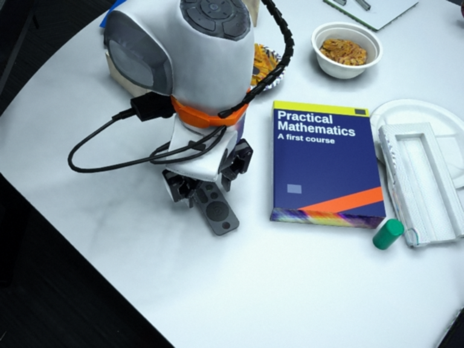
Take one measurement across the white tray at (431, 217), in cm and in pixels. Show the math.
Actual size ~ 21.9 cm
Opposite edges: (401, 123), (439, 242)
Apparent size = sqrt((439 - 401)**2 + (242 - 123)**2) = 125 px
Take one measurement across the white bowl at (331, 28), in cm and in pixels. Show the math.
Actual size ~ 14.3 cm
Opposite edges: (317, 59), (376, 36)
Apparent size = sqrt((376 - 317)**2 + (59 - 36)**2) = 63 px
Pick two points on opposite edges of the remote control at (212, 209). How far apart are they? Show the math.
Actual size ~ 4.6 cm
Opposite edges: (204, 215), (226, 201)
Apparent size = sqrt((226 - 204)**2 + (215 - 201)**2) = 26 px
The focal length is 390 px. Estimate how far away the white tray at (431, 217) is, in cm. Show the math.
Depth = focal length * actual size / apparent size = 390 * 21.9 / 125 = 68.3 cm
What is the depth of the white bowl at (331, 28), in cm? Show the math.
Depth = focal length * actual size / apparent size = 390 * 14.3 / 63 = 88.5 cm
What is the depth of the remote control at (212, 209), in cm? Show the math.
Depth = focal length * actual size / apparent size = 390 * 4.6 / 26 = 69.0 cm
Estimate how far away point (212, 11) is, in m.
0.374
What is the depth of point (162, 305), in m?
0.576
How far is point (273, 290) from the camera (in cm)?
59.8
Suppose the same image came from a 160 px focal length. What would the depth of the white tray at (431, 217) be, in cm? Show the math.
Depth = focal length * actual size / apparent size = 160 * 21.9 / 125 = 28.0 cm
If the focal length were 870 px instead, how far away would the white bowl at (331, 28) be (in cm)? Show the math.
Depth = focal length * actual size / apparent size = 870 * 14.3 / 63 = 197.5 cm
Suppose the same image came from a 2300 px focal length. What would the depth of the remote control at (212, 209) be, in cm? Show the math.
Depth = focal length * actual size / apparent size = 2300 * 4.6 / 26 = 406.9 cm
